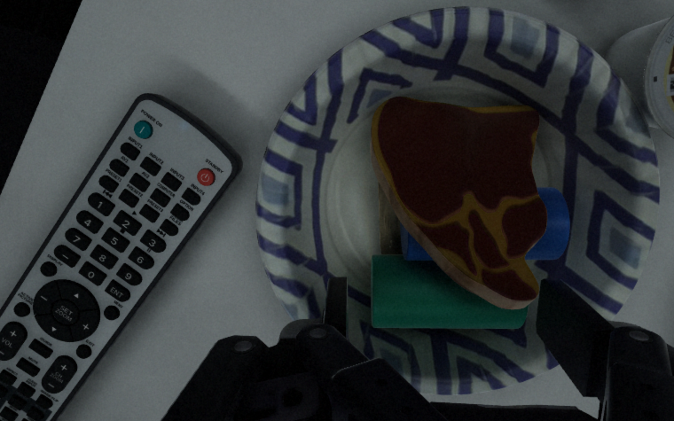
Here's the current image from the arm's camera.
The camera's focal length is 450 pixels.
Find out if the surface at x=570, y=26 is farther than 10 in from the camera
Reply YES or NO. NO
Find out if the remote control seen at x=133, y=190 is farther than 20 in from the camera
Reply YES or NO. NO
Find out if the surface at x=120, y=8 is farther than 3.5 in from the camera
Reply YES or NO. YES
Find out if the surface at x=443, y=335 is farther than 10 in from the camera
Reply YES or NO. NO
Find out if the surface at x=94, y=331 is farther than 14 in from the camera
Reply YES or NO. NO
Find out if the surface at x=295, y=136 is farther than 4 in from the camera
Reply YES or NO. YES
